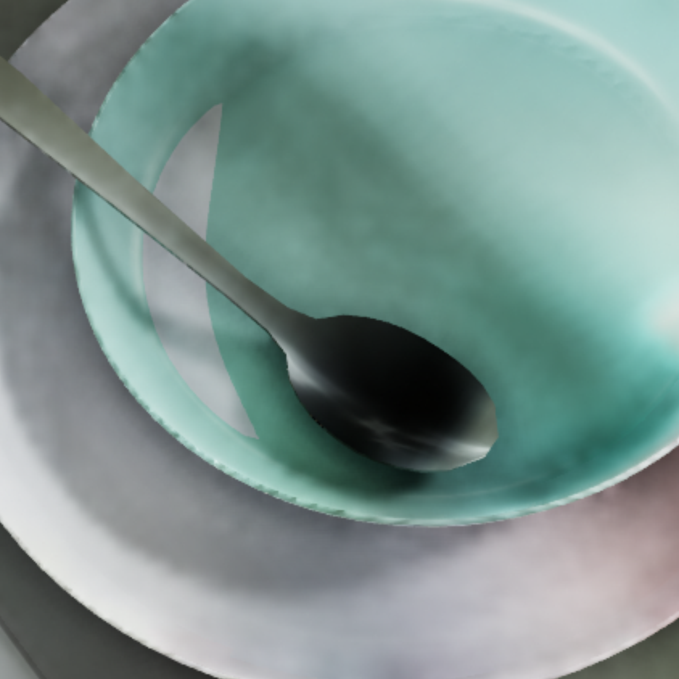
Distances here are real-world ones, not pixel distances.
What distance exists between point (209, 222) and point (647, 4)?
14.5 cm

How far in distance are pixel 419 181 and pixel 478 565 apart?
0.377 feet

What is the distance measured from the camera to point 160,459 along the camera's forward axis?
252mm

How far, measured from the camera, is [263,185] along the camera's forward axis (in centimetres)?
28.7

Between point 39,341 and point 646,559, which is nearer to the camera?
point 646,559

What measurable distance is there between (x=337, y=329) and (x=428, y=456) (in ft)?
0.147

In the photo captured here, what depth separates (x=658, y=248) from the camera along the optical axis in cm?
26.5

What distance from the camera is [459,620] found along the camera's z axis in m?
0.228

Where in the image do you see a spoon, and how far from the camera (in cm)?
(409,411), 24.9 cm

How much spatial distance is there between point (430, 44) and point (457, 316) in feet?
0.323

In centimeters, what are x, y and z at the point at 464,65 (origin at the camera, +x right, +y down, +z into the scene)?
(4.0, -8.7, 30.0)

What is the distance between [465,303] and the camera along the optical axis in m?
0.264

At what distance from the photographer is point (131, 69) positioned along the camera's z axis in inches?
10.93

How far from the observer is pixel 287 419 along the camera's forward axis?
255 millimetres

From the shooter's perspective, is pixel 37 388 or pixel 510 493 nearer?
pixel 510 493

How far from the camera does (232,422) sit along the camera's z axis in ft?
0.839

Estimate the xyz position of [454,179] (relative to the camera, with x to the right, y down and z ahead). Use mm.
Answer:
(34, -48, 282)

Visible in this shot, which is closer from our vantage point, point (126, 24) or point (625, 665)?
point (625, 665)
